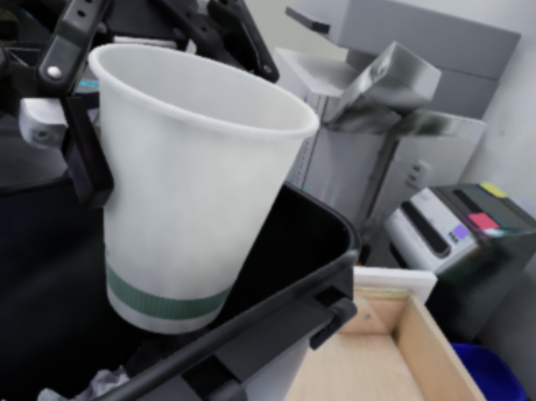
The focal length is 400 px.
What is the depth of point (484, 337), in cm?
156.7
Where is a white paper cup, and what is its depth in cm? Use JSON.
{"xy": [162, 154], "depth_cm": 12.7}
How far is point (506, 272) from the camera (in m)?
1.21
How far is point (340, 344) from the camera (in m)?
0.59
